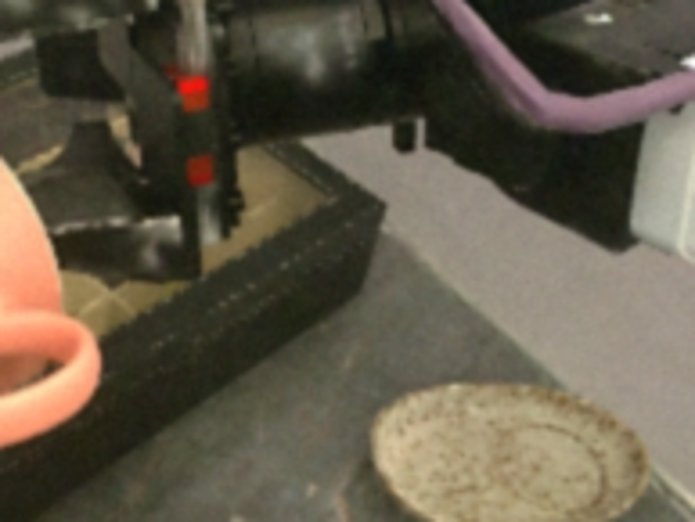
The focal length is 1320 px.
### how far away is the speckled ceramic plate at (549, 441) from the camera in this shot
A) 79.7 cm
B) 273.9 cm
C) 147.8 cm
D) 507.7 cm
A

### Work out how much farther the point at (570, 484) lies from the camera than the point at (1, 235) does.
A) 43.8 cm
B) 25.3 cm
A

### Can you tell how far the point at (1, 336) is from the camera?
A) 33.4 cm
B) 52.1 cm
A

### The point at (390, 397) vs the point at (621, 30): is the first one nearer the camera?
A) Yes
B) No
B

### What is the true 3D distance from the speckled ceramic plate at (549, 441) to the point at (1, 235)?
A) 222.5 cm
B) 51.8 cm
C) 136.9 cm
D) 84.3 cm
B

### Please report the distance between the lens and the point at (142, 437).
A) 40.6 cm
B) 73.9 cm
C) 22.3 cm
B

### How far away from the viewer does the point at (210, 379) sit?
A) 274.3 cm
B) 76.5 cm
C) 144.9 cm
B

